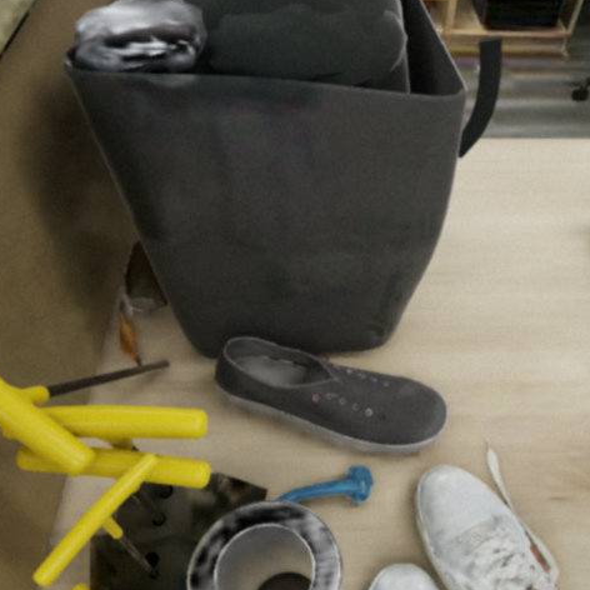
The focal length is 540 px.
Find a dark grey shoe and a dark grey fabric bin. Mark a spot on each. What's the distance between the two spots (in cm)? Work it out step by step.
Dark grey shoe: pixel (334, 411), depth ~ 52.9 cm
Dark grey fabric bin: pixel (335, 210), depth ~ 46.1 cm
Gap in the image plane ~ 18.2 cm
Depth gap = 52.9 - 46.1 = 6.8 cm
Distance = sqrt(gap in the image plane**2 + depth gap**2) = sqrt(18.2**2 + 6.8**2) = 19.4 cm
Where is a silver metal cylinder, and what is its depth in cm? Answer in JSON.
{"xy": [229, 569], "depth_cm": 37.6}
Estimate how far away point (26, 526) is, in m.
0.458
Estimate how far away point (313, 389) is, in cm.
52.4
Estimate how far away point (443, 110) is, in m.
0.400
